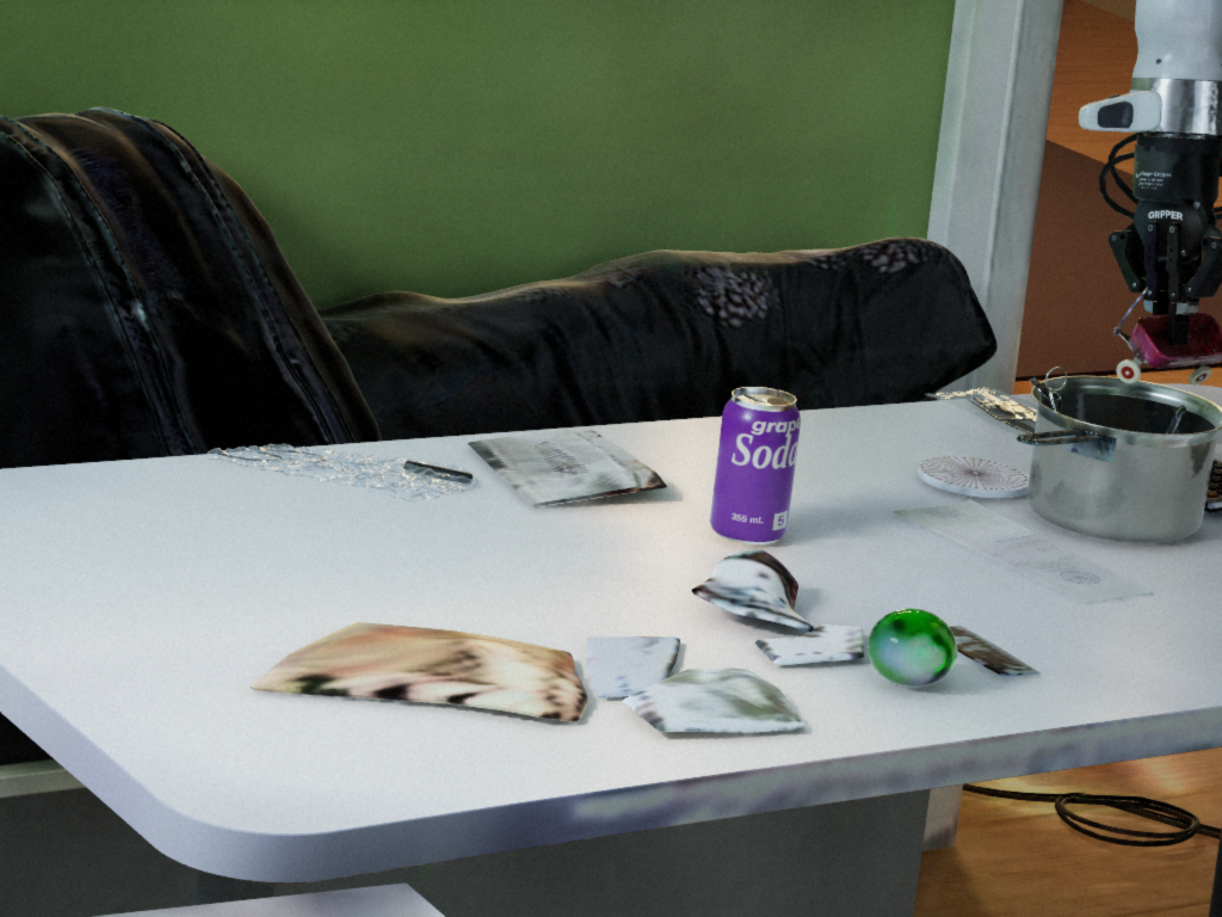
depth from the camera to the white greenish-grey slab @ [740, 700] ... 9.4 feet.
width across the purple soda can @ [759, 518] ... 0.2 feet.
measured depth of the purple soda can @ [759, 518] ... 10.7 feet.
